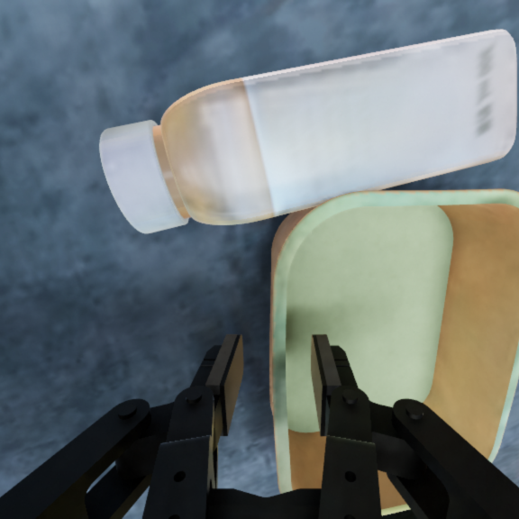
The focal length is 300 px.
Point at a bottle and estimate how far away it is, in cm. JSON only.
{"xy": [386, 99], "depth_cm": 10.3}
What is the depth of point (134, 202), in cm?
10.1
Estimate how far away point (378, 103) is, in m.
0.103
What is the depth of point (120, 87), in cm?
12.9
